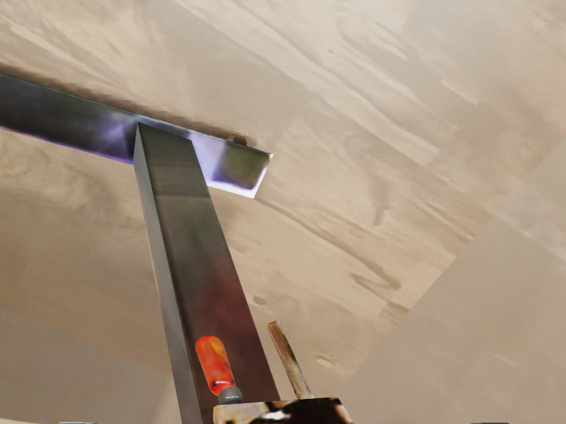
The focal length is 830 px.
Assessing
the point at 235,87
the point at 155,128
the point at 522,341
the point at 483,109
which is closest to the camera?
the point at 155,128

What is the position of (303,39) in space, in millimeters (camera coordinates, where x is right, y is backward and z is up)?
(32, -1290, 267)

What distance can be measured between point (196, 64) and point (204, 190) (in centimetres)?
27.7

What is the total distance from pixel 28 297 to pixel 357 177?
0.599 metres

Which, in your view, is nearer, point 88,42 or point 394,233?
point 88,42

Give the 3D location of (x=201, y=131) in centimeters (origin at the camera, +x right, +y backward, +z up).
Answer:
(-13.0, -132.6, 12.9)

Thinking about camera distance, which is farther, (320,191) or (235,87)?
(320,191)

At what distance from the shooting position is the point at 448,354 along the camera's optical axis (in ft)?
5.534

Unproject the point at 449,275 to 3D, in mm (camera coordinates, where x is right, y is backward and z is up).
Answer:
(318, -1587, -123)

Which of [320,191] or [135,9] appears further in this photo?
[320,191]

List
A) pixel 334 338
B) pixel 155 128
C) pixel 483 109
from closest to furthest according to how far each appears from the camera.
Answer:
1. pixel 155 128
2. pixel 483 109
3. pixel 334 338

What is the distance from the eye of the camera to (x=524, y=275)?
5.343 ft

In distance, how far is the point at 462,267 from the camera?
1.584 meters

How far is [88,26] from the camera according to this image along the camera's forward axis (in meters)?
1.205

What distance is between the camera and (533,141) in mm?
1480

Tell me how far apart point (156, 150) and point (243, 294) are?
32.8 cm

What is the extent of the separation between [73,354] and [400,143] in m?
0.691

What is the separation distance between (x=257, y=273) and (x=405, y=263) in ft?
0.925

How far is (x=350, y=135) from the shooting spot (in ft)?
4.561

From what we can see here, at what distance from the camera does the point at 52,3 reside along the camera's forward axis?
3.868ft

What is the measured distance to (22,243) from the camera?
1350 millimetres

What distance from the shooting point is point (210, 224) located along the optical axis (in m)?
0.994

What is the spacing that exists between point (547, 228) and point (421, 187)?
0.292 meters
